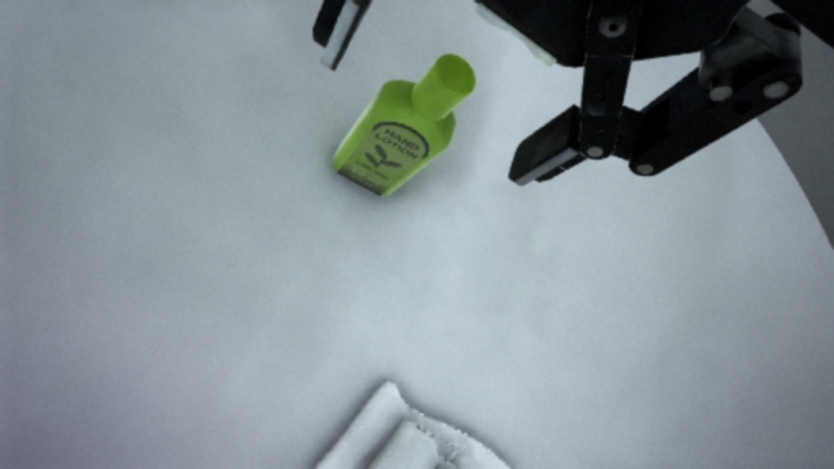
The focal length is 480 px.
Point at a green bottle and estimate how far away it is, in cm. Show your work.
Position in the image: (403, 140)
Opposite edges: (360, 116), (426, 164)
Size in pixels = sqrt((426 - 360)**2 + (164 - 116)**2) = 82 px
Physical size ~ 4.2 cm
Depth = focal length * physical size / size in pixels = 480 * 4.2 / 82 = 24.6 cm
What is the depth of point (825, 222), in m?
1.02
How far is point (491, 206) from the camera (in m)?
0.34
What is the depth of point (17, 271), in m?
0.21
